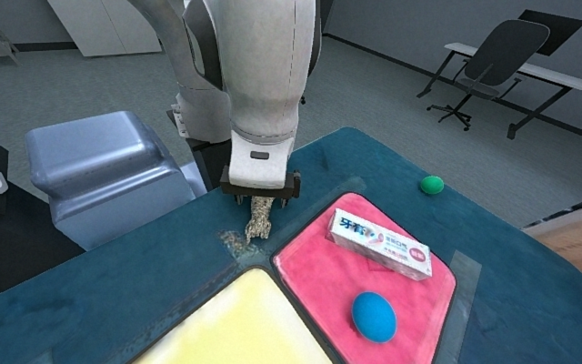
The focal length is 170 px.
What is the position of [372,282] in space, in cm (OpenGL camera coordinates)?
(15.2, -18.8, -32.3)

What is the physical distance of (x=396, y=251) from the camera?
32.9cm

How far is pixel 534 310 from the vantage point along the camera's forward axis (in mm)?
337

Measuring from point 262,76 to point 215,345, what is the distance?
1.124 ft

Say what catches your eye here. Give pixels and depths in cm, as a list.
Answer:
- green ball [435, 183]: 46.9 cm
- blue ball [374, 319]: 24.0 cm

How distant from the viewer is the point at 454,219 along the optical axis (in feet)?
1.487

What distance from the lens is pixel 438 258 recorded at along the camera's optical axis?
1.223 feet

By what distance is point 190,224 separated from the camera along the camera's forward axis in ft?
1.140

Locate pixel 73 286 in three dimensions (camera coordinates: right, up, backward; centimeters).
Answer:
(-33.1, -15.8, -26.3)

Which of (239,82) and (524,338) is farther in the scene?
(524,338)

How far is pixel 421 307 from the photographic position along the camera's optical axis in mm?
309

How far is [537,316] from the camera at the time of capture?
331mm

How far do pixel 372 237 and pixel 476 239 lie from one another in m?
0.309

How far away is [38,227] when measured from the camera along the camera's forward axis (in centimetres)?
38.4

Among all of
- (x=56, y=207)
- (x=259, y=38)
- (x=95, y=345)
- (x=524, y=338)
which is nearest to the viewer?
(x=259, y=38)

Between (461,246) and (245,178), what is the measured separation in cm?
52.3

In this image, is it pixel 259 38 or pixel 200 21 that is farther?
pixel 200 21

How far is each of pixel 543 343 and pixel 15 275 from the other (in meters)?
1.052
